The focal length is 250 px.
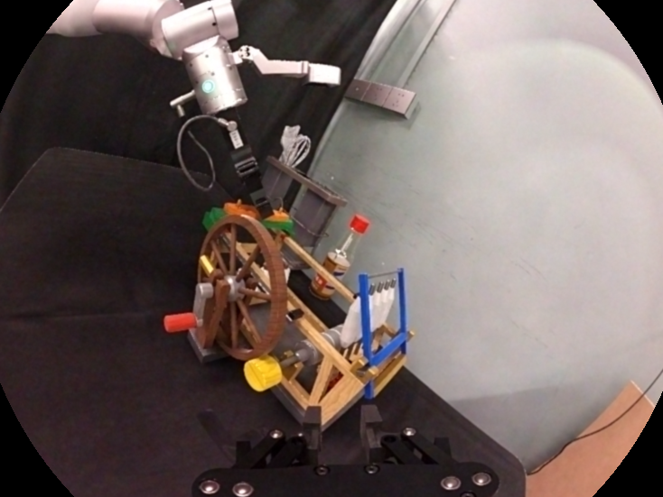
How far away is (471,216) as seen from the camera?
0.584 m

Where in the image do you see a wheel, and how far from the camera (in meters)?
[273,255], 0.180 meters

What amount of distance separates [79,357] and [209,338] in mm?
140

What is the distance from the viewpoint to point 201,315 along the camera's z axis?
0.192m

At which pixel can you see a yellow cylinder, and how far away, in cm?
(262,379), 17.6 cm

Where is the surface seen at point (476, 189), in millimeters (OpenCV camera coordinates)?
(390, -158, 575)

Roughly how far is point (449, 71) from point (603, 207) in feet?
2.029

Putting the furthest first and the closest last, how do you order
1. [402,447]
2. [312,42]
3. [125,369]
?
[312,42]
[125,369]
[402,447]

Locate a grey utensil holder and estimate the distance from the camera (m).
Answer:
(318, 190), 0.454 m

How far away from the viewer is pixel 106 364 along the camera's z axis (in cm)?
14.1

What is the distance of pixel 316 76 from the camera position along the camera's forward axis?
247mm

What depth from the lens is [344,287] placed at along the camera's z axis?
1.050 feet

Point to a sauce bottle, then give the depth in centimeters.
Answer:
(341, 256), 42.7 centimeters

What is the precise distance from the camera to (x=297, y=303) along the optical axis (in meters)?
0.355

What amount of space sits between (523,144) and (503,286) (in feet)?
1.282

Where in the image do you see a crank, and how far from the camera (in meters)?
(194, 321), 0.187 meters

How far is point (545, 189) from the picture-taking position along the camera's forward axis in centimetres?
46.3

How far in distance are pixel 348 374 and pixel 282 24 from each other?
107.8 centimetres

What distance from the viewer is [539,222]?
0.476 m

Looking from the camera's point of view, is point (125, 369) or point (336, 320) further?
point (336, 320)

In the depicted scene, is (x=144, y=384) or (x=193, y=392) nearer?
(x=144, y=384)

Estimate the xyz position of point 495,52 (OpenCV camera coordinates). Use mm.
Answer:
(527, -632, 493)
